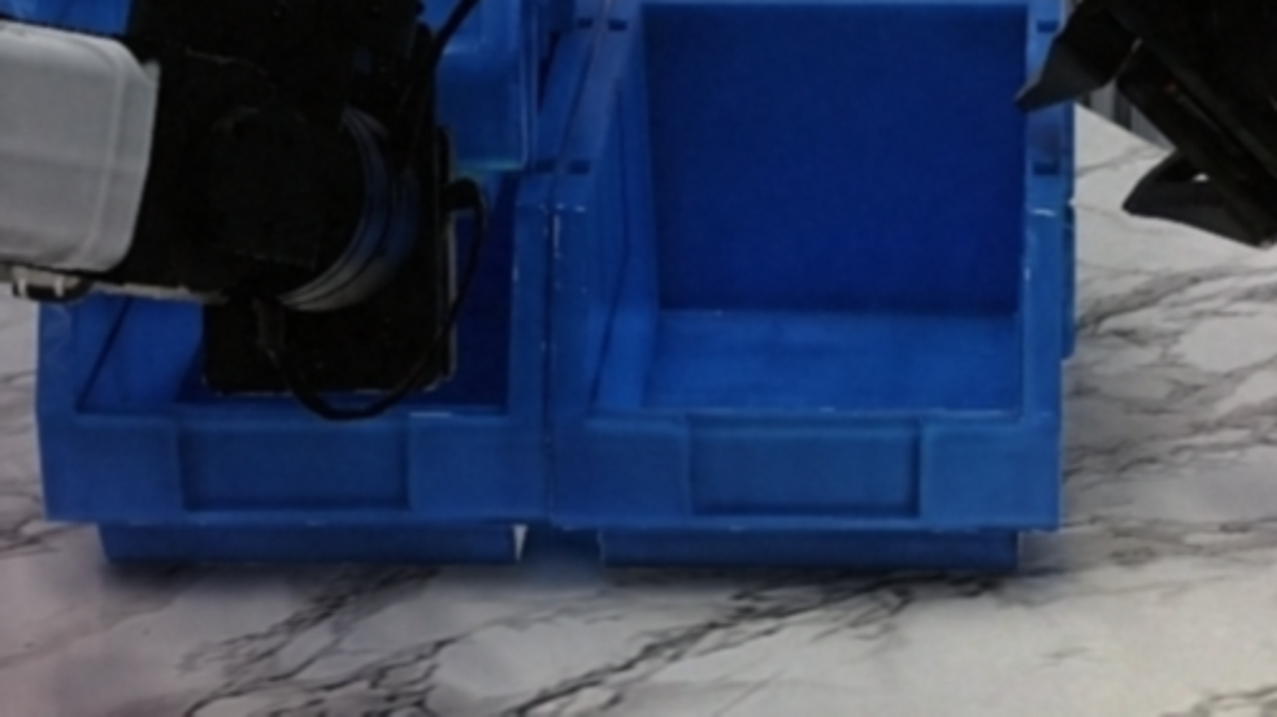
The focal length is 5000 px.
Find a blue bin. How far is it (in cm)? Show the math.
Location: (786, 393)
Edge pixels: (549, 282), (1076, 282)
Span in the image = 1076 − 549 = 527 px
Physical span ≈ 15.6 cm
Distance = focal length × physical span ÷ span in the image = 5000 × 15.6 ÷ 527 = 148.0 cm
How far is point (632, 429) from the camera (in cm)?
147.7
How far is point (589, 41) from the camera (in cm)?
162.8
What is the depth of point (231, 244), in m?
1.204
